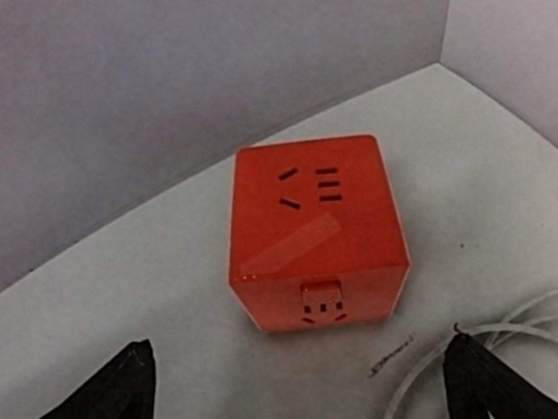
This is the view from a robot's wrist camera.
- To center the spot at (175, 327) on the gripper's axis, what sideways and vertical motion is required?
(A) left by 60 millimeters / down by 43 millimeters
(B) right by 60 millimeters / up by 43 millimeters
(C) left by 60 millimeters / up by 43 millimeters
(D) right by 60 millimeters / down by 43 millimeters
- A
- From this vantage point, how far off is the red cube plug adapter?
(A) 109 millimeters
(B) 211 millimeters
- A
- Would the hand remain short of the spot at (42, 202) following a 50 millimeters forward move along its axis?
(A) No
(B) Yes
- B
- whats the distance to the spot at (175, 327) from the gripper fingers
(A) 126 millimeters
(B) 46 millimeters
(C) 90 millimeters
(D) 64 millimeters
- C
